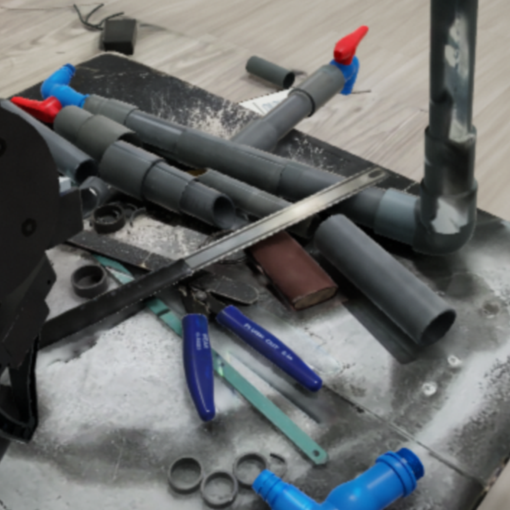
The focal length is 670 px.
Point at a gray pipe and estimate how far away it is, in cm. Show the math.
Pixel: (405, 294)
Endpoints: (323, 221), (444, 335)
Size in pixels = √((444 − 323)² + (335 − 221)²) = 166 px
Real size ≈ 12.2 cm
Depth = focal length × real size ÷ size in pixels = 670 × 12.2 ÷ 166 = 49.2 cm
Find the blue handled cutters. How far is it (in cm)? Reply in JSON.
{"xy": [198, 320], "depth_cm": 47.2}
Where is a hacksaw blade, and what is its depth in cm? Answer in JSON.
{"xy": [188, 262], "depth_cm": 50.4}
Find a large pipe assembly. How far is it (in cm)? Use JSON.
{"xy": [452, 100], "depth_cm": 43.1}
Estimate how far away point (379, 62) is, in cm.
130.4
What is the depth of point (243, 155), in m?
0.577
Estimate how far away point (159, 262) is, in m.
0.523
